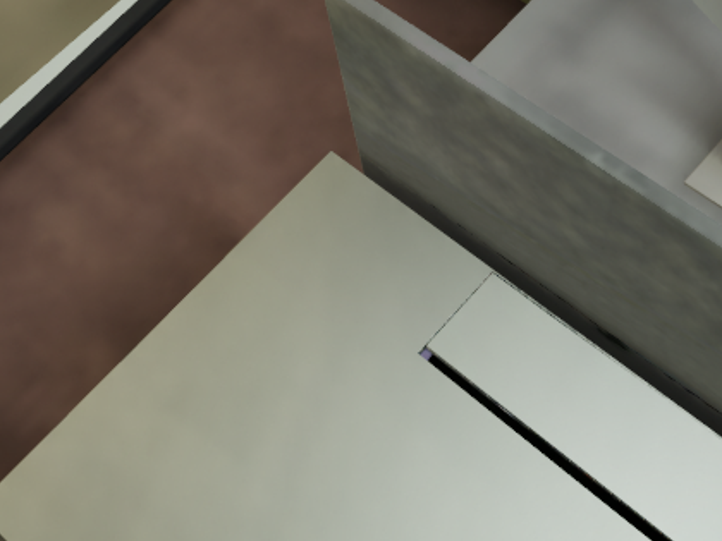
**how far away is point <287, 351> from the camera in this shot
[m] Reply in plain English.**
1.63 m from the camera.

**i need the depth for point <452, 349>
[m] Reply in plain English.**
It's 1.60 m away.

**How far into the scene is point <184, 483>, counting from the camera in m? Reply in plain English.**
Roughly 1.56 m from the viewpoint.

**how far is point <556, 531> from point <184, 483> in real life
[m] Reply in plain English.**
Straight line: 0.52 m.

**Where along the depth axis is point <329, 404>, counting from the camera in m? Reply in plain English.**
It's roughly 1.59 m from the lens.

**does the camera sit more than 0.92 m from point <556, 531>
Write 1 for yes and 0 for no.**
1

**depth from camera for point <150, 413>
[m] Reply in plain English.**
I'd say 1.61 m.

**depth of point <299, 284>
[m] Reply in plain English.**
About 1.67 m from the camera.

